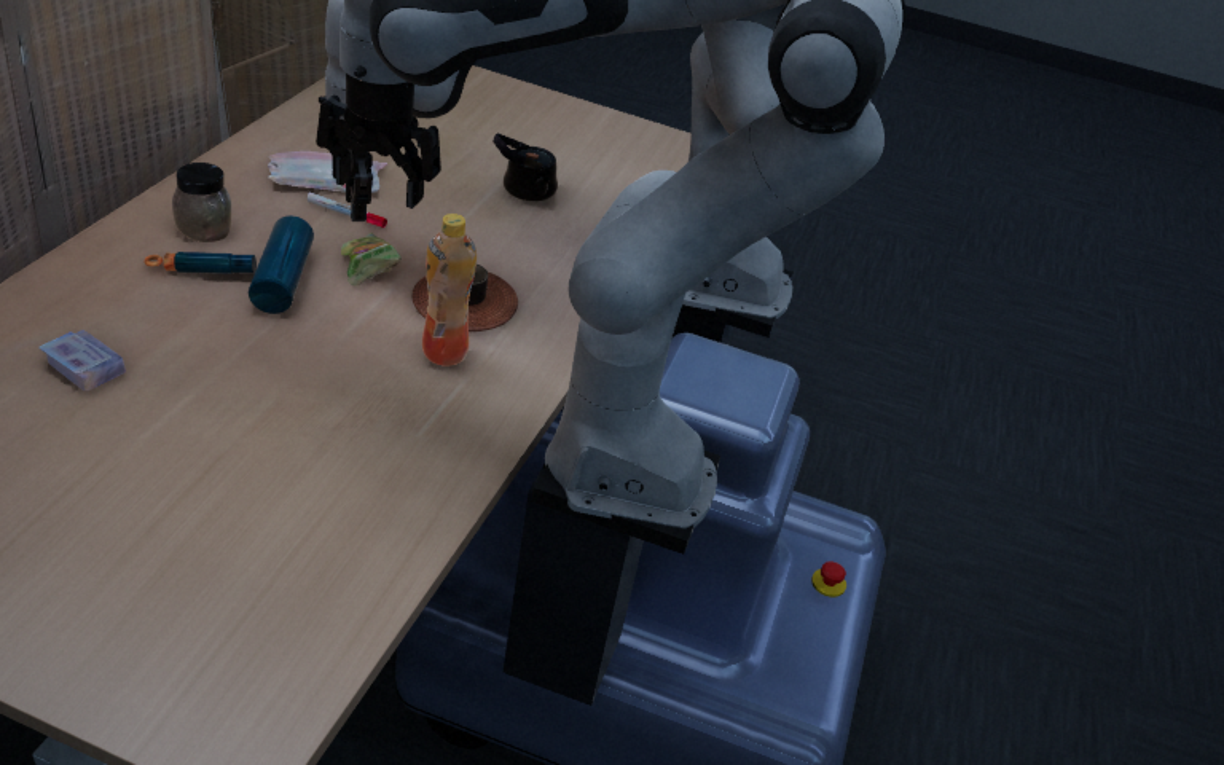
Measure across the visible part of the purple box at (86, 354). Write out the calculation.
Real span ≈ 6.7 cm
Endpoints: (67, 379), (98, 339)
Span in the image = √((98 − 67)² + (379 − 339)²) = 51 px
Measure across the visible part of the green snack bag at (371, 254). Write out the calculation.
Real span ≈ 7.1 cm
Endpoints: (349, 265), (391, 245)
Span in the image = √((391 − 349)² + (265 − 245)²) = 47 px
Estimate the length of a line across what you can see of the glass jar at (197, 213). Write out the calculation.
Real span ≈ 8.2 cm
Endpoints: (174, 213), (231, 213)
Span in the image = 231 − 174 = 57 px
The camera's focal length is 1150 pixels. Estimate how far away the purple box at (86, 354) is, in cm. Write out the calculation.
Depth = focal length × real span ÷ span in the image = 1150 × 6.7 ÷ 51 = 151.1 cm
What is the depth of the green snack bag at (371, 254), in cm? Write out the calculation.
Depth = focal length × real span ÷ span in the image = 1150 × 7.1 ÷ 47 = 173.7 cm
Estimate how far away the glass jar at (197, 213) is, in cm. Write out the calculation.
Depth = focal length × real span ÷ span in the image = 1150 × 8.2 ÷ 57 = 165.4 cm
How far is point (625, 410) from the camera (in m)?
1.367
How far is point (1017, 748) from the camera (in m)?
2.121
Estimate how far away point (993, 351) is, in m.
3.118
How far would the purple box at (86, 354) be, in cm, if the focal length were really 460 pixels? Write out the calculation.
Depth = focal length × real span ÷ span in the image = 460 × 6.7 ÷ 51 = 60.4 cm
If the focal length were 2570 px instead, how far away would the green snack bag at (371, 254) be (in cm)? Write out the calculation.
Depth = focal length × real span ÷ span in the image = 2570 × 7.1 ÷ 47 = 388.2 cm
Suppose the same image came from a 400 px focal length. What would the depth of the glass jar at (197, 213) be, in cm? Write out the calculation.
Depth = focal length × real span ÷ span in the image = 400 × 8.2 ÷ 57 = 57.5 cm
